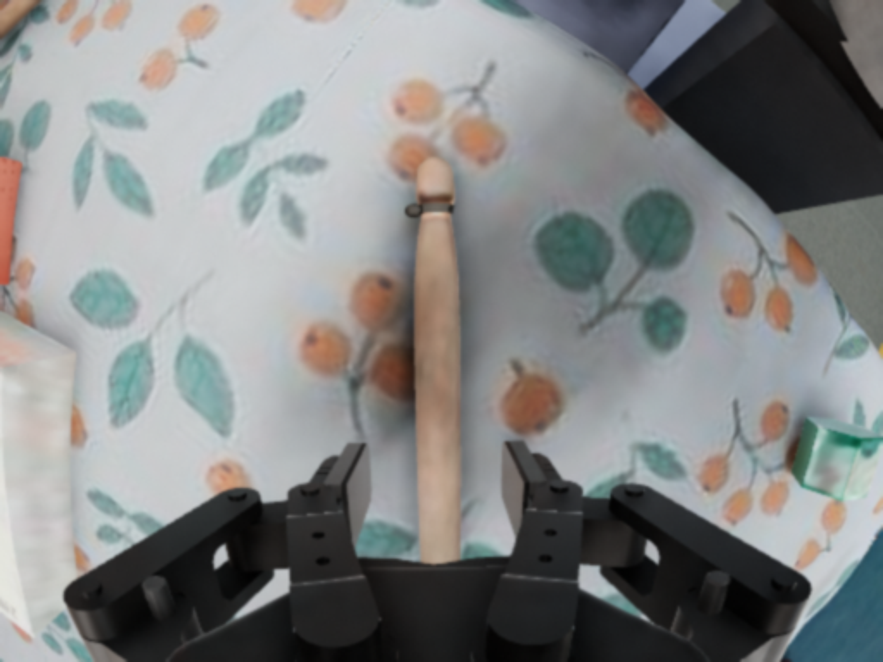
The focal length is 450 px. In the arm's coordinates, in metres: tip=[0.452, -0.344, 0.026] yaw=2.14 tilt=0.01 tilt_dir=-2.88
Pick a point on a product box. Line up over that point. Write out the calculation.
Product box: at (49, 492)
Going straight down, the gripper lands at: (435, 460)
Offset right in the picture ≈ -0.199 m
Offset up in the picture ≈ -0.032 m
Picture right, in the arm's axes = (cos(yaw), sin(yaw)) = (cos(2.14), sin(2.14)) = (-0.539, 0.842)
Picture up, in the arm's axes = (-sin(yaw), cos(yaw)) = (-0.842, -0.539)
Move = offset right × picture right + offset up × picture up = -0.199 × (-0.539, 0.842) + (-0.032) × (-0.842, -0.539) = (0.134, -0.150) m
New position = tip + move = (0.452, -0.344) + (0.134, -0.150) = (0.586, -0.494) m
Distance to move = √(0.134² + (-0.150)²) = 0.201 m
Lined up to begin with (within 0.02 m)? 0.201 ≥ 0.02, so no
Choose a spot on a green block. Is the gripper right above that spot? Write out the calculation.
Green block: at (820, 435)
Going straight down, the gripper lands at: (435, 460)
Offset right in the picture ≈ 0.179 m
Offset up in the picture ≈ -0.004 m
Picture right, in the arm's axes = (cos(yaw), sin(yaw)) = (cos(2.14), sin(2.14)) = (-0.539, 0.842)
Picture up, in the arm's axes = (-sin(yaw), cos(yaw)) = (-0.842, -0.539)
Move = offset right × picture right + offset up × picture up = 0.179 × (-0.539, 0.842) + (-0.004) × (-0.842, -0.539) = (-0.093, 0.153) m
New position = tip + move = (0.452, -0.344) + (-0.093, 0.153) = (0.359, -0.191) m
Distance to move = √((-0.093)² + 0.153²) = 0.179 m
Lined up (within 0.02 m)? 0.179 ≥ 0.02, so no
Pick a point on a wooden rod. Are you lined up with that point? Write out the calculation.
Wooden rod: at (432, 276)
Going straight down, the gripper lands at: (435, 460)
Offset right in the picture ≈ -0.001 m
Offset up in the picture ≈ 0.066 m
Picture right, in the arm's axes = (cos(yaw), sin(yaw)) = (cos(2.14), sin(2.14)) = (-0.539, 0.842)
Picture up, in the arm's axes = (-sin(yaw), cos(yaw)) = (-0.842, -0.539)
Move = offset right × picture right + offset up × picture up = -0.001 × (-0.539, 0.842) + 0.066 × (-0.842, -0.539) = (-0.055, -0.036) m
New position = tip + move = (0.452, -0.344) + (-0.055, -0.036) = (0.397, -0.380) m
Distance to move = √((-0.055)² + (-0.036)²) = 0.066 m
Lined up (within 0.02 m)? 0.066 ≥ 0.02, so no
